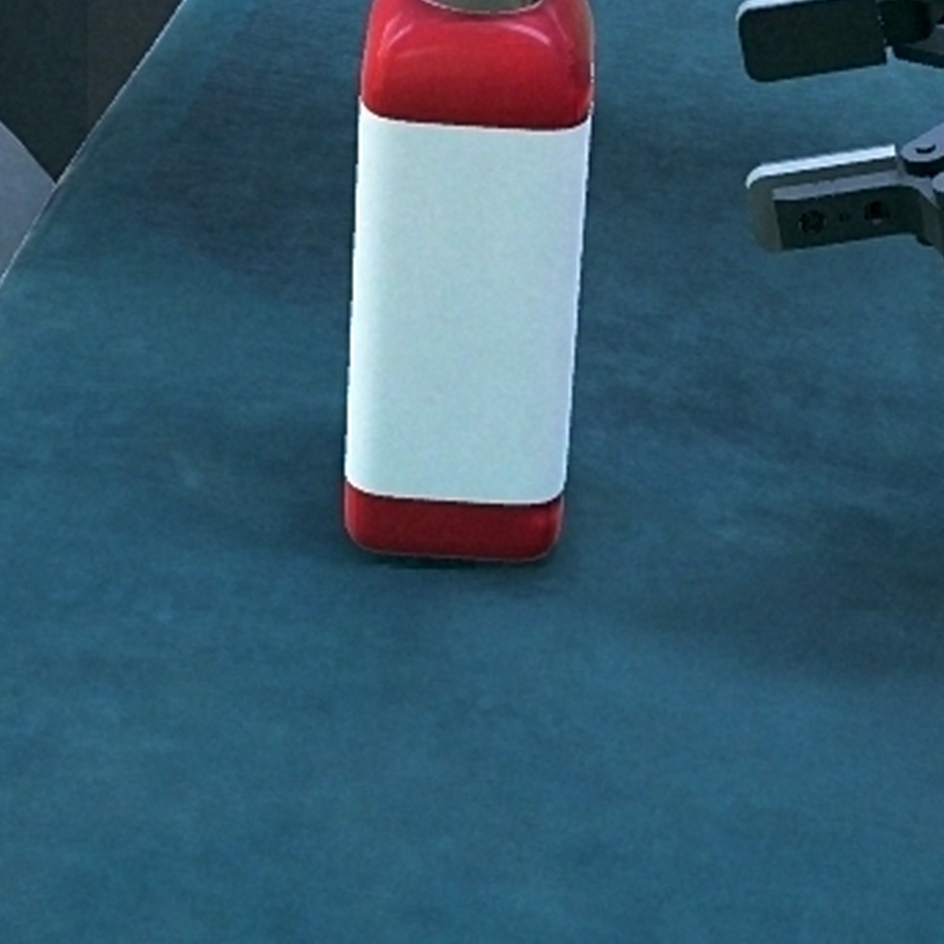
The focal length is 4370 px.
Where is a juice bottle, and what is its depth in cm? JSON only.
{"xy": [510, 110], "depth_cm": 108.6}
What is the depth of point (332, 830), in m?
1.053
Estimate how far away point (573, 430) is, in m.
1.218
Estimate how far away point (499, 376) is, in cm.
112.4
